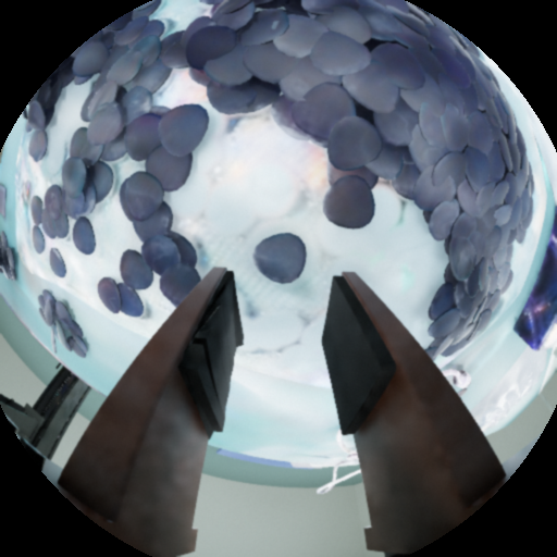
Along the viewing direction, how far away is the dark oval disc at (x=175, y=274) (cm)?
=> The depth is 7.6 centimetres.
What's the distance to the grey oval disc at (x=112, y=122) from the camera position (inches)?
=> Approximately 1.8 inches.
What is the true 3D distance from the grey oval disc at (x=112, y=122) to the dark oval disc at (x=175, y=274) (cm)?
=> The distance is about 7.0 centimetres.
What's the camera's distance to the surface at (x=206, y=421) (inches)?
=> The depth is 1.3 inches.
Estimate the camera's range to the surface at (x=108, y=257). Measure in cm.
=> That's 7.8 centimetres.
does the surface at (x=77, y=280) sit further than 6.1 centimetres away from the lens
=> Yes
